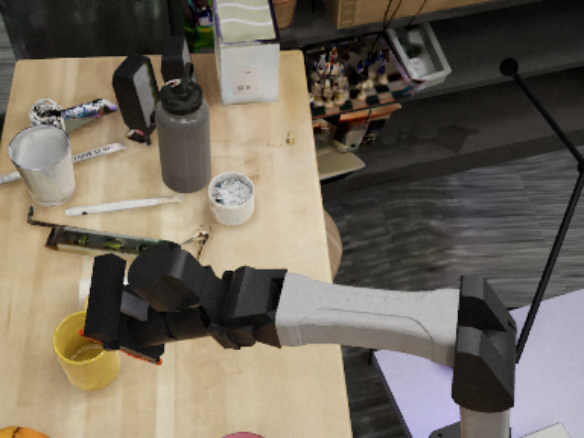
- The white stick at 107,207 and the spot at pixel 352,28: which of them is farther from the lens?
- the spot at pixel 352,28
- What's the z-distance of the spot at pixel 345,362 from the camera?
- 2.3m
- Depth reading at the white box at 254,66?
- 1.5m
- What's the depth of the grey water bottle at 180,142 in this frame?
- 1.3m
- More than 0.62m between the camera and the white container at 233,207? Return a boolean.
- true
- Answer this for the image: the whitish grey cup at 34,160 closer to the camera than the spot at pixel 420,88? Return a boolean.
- true
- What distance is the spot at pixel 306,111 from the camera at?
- 1.6m
